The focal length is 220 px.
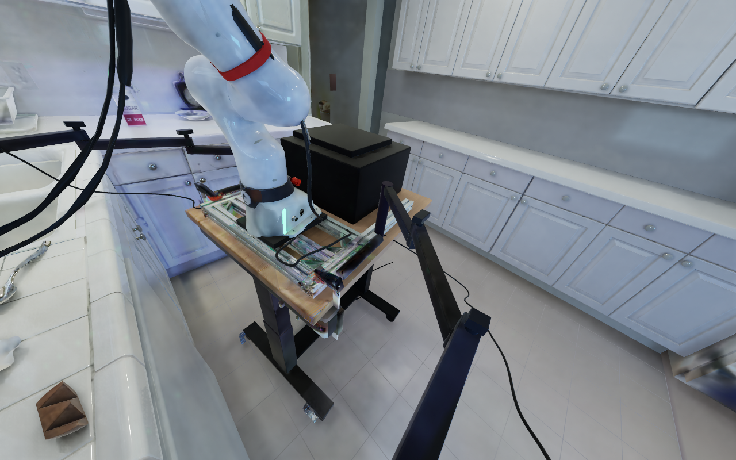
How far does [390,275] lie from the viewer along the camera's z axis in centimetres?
176.4

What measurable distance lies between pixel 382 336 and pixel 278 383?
2.000ft

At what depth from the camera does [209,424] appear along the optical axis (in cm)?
52.6

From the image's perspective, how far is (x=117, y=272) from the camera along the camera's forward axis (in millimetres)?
457

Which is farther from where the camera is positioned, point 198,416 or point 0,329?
point 198,416

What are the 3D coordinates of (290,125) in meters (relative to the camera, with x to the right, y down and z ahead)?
(-0.157, -0.212, 0.440)

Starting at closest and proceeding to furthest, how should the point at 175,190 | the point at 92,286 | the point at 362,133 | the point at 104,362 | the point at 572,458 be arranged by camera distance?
the point at 104,362 < the point at 92,286 < the point at 362,133 < the point at 572,458 < the point at 175,190

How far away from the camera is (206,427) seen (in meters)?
0.492

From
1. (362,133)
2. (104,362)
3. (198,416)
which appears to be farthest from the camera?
(362,133)

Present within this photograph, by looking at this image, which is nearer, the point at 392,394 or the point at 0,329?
the point at 0,329

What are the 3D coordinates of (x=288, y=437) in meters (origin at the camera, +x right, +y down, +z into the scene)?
(-0.343, 0.900, 0.939)

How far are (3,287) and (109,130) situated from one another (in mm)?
1190

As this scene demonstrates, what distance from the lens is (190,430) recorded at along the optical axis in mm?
395

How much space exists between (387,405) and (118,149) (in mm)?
1791

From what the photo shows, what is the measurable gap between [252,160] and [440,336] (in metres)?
1.438

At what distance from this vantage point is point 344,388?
1.104 m

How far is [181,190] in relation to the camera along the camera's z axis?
1.291 metres

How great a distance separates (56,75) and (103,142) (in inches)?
48.41

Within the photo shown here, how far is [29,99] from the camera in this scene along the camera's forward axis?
3.734 feet

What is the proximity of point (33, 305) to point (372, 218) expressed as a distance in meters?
0.774

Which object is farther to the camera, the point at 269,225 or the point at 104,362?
the point at 269,225

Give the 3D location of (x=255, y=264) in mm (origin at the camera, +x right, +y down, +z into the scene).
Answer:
(-300, 91, 574)

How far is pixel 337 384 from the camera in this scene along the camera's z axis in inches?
43.95
